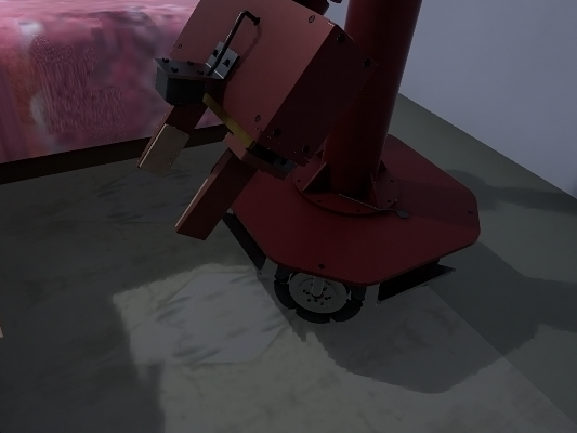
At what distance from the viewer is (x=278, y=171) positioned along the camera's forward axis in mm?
274

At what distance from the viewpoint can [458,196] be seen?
3.557ft

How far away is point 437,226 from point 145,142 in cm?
72.9

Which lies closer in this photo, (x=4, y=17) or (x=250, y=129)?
(x=250, y=129)

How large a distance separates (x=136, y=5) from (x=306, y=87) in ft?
3.19

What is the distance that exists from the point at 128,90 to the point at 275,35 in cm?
83.6

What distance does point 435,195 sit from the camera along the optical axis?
3.536 ft

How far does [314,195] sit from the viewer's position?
1011 millimetres

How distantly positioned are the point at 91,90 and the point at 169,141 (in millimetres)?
727

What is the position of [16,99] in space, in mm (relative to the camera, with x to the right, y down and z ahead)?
(-529, -228, 897)

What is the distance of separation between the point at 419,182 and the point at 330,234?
1.067ft

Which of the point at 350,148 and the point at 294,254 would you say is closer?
the point at 294,254

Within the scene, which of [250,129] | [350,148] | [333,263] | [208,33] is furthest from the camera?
[350,148]

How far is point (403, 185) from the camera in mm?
1097

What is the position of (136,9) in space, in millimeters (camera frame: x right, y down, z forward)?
(-337, -461, 1021)

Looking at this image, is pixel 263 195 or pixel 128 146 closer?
pixel 263 195

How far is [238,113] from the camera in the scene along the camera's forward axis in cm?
26.4

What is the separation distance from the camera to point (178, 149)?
1.154ft

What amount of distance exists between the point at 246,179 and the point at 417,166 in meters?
0.96

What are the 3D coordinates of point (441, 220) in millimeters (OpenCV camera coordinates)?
(338, 9, 1002)

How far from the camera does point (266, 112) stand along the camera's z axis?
0.25m

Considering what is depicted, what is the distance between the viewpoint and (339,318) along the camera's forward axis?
39.01 inches

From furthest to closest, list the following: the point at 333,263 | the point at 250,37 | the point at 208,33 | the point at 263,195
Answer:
the point at 263,195, the point at 333,263, the point at 208,33, the point at 250,37
